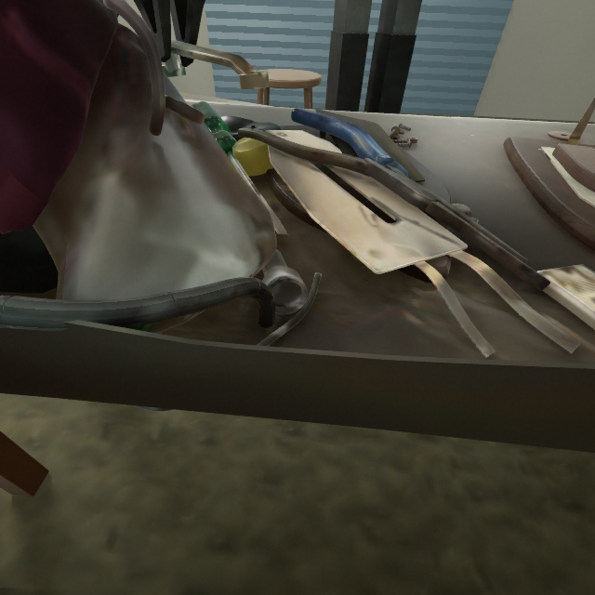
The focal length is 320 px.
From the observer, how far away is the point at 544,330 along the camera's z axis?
13.1 cm

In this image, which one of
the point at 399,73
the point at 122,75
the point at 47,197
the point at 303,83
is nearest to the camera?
the point at 47,197

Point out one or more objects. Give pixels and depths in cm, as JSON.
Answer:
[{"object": "brown base plate", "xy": [533, 172], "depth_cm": 24.5}, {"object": "cream slotted sheet", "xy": [403, 235], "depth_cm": 15.8}, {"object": "blue handled pliers", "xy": [368, 160], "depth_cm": 19.3}, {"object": "white slotted plate", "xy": [580, 189], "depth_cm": 21.9}]

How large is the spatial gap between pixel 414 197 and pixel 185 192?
0.12 metres

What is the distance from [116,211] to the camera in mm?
88

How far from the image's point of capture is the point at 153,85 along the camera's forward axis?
92 mm

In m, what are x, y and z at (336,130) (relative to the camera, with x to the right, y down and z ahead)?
(0.029, -0.125, 0.242)

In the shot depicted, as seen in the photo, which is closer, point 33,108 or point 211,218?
point 33,108

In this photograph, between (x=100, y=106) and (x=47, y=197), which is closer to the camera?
(x=47, y=197)

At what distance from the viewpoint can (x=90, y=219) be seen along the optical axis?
83 mm

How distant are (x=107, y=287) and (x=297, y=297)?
0.231 ft

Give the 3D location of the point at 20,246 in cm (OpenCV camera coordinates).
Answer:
(-11.2, -2.0, 13.1)

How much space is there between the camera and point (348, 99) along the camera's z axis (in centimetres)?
65.6

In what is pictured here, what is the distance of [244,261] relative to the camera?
104 millimetres

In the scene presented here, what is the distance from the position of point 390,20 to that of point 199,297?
29.83 inches

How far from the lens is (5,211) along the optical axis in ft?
0.21

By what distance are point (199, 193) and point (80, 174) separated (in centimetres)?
3.4

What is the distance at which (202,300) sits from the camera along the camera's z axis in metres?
0.08
